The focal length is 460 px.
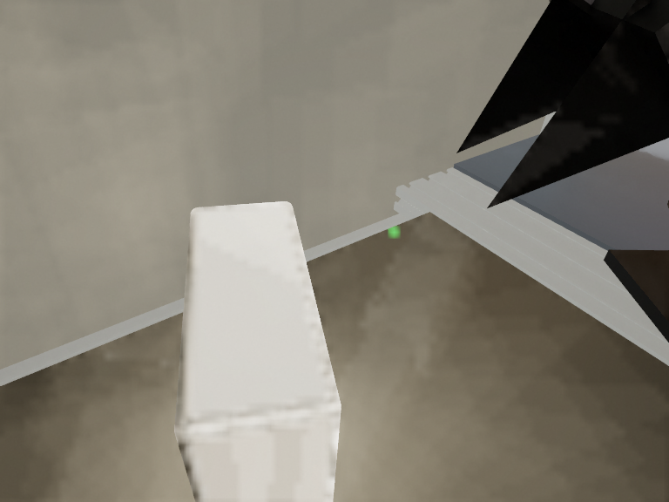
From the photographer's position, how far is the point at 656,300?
359mm

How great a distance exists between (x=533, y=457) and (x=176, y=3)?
1.131 ft

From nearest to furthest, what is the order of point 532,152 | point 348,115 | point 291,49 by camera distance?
point 532,152 < point 291,49 < point 348,115

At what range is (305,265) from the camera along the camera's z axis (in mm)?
195

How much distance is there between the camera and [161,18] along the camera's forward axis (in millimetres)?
286

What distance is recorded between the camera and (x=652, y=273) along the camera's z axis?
386mm

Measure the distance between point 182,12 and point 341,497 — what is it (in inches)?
11.80

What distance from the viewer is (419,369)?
12.24 inches

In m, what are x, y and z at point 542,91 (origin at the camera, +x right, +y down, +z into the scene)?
(0.112, -0.086, 0.250)

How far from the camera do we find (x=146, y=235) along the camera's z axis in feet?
1.174

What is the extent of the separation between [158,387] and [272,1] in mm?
269

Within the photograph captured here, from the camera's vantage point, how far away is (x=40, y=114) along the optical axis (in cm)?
27.4

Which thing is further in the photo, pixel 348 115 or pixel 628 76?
pixel 348 115

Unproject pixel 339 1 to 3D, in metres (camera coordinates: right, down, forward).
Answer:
(0.004, -0.189, 0.351)

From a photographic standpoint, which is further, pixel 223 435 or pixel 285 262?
pixel 285 262

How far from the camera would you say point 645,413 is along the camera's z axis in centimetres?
29.2

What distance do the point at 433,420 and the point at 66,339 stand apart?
28.4cm

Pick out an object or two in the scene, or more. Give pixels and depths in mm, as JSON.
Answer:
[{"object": "box", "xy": [228, 390], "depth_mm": 143}]
